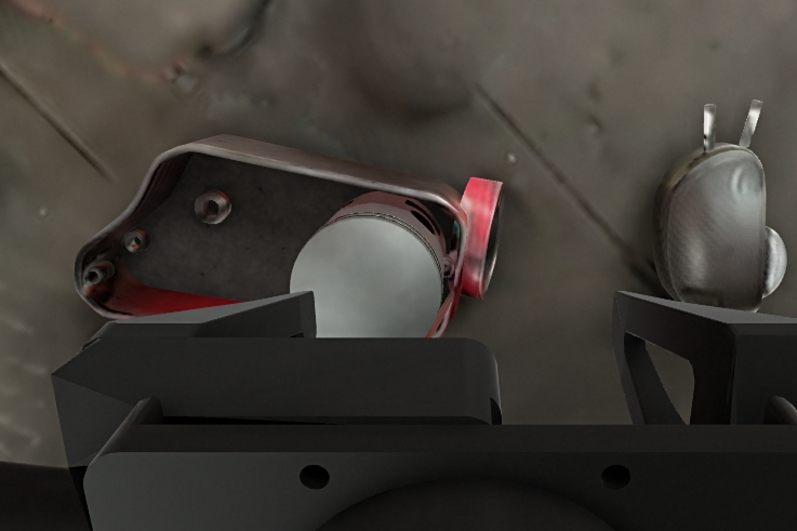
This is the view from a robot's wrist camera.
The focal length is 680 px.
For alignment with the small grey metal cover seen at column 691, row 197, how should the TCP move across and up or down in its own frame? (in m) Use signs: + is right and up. (0.113, -0.012)
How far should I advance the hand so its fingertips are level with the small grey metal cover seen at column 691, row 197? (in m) 0.144
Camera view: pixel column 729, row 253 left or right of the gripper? right
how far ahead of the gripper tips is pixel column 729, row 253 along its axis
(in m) 0.140
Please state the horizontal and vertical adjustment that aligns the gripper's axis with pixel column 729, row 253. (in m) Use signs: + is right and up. (0.134, -0.040)
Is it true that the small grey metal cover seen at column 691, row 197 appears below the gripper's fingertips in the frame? no
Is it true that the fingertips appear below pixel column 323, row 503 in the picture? no
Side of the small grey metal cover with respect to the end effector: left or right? right
